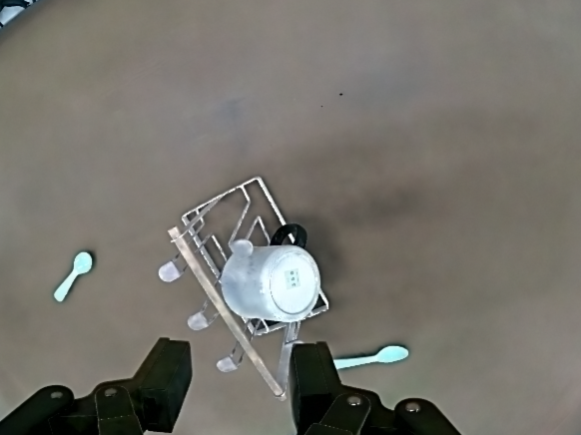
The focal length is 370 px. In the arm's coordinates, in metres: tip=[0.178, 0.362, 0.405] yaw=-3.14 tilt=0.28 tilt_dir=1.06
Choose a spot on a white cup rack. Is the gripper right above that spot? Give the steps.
White cup rack: at (247, 249)
Going straight down, the gripper lands at: (296, 185)
Offset right in the image ~ -0.038 m
Offset up in the image ~ -0.034 m
Image right, in the arm's axes = (cos(yaw), sin(yaw)) = (cos(-3.14), sin(-3.14)) = (-1.000, -0.002)
Image up, in the arm's axes = (-sin(yaw), cos(yaw)) = (0.002, -1.000)
Move = offset right * image right + offset up * image up = -0.038 * (-1.000, -0.002) + (-0.034) * (0.002, -1.000) = (0.038, 0.034) m
Goal = tip + move = (0.178, 0.362) + (0.038, 0.034) = (0.216, 0.396) m
Length of the move = sqrt(0.038**2 + 0.034**2) = 0.051 m
Lined up (within 0.02 m)? 0.051 >= 0.02, so no
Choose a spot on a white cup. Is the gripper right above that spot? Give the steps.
White cup: at (285, 273)
Going straight down, the gripper lands at: (296, 185)
Offset right in the image ~ 0.001 m
Offset up in the image ~ -0.068 m
Image right, in the arm's axes = (cos(yaw), sin(yaw)) = (cos(-3.14), sin(-3.14)) = (-1.000, -0.002)
Image up, in the arm's axes = (-sin(yaw), cos(yaw)) = (0.002, -1.000)
Move = offset right * image right + offset up * image up = 0.001 * (-1.000, -0.002) + (-0.068) * (0.002, -1.000) = (-0.001, 0.068) m
Goal = tip + move = (0.178, 0.362) + (-0.001, 0.068) = (0.177, 0.430) m
Length of the move = sqrt((-0.001)**2 + 0.068**2) = 0.068 m
Lined up (within 0.02 m)? 0.068 >= 0.02, so no
